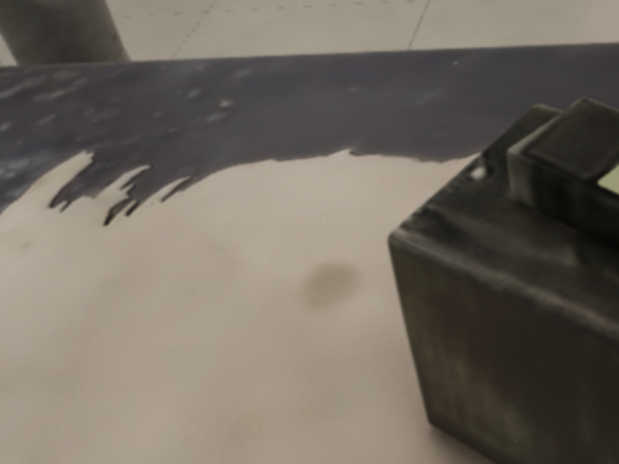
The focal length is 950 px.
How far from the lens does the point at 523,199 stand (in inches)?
13.12

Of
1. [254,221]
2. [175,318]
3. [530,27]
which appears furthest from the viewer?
[530,27]

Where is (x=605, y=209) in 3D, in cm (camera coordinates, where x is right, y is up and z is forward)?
(9.4, 0.7, 29.9)

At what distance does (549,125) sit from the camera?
33.1 cm

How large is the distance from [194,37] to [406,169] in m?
1.91

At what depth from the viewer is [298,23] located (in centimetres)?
230.5

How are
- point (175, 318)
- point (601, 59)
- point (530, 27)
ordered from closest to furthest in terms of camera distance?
point (175, 318), point (601, 59), point (530, 27)

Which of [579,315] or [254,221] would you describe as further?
[254,221]

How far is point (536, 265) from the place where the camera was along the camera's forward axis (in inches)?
12.16

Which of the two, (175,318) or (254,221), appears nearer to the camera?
(175,318)

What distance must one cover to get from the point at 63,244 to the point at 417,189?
212mm

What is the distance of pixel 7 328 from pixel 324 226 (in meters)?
0.18

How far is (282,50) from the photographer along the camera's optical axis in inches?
87.26

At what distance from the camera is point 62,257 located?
1.837 ft

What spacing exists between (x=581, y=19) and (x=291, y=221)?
65.67 inches

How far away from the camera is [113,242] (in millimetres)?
559

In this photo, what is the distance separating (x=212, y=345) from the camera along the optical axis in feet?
1.56

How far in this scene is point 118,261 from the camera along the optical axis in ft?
1.79

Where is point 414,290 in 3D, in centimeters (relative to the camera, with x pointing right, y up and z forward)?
(3.8, -2.1, 34.6)

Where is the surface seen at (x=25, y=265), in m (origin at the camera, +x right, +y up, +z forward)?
(-0.166, -0.019, 0.562)

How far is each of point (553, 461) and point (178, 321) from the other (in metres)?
0.22

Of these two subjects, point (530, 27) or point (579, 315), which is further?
point (530, 27)

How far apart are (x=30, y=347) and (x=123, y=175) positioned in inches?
5.74
